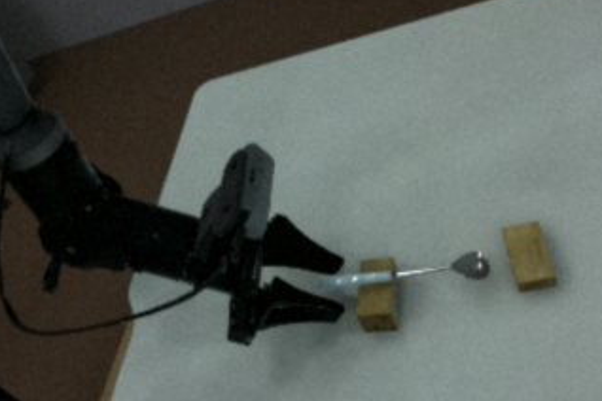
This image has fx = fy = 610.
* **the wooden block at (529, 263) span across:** 3.0 cm
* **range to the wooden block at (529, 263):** 49.2 cm
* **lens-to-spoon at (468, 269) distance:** 49.9 cm
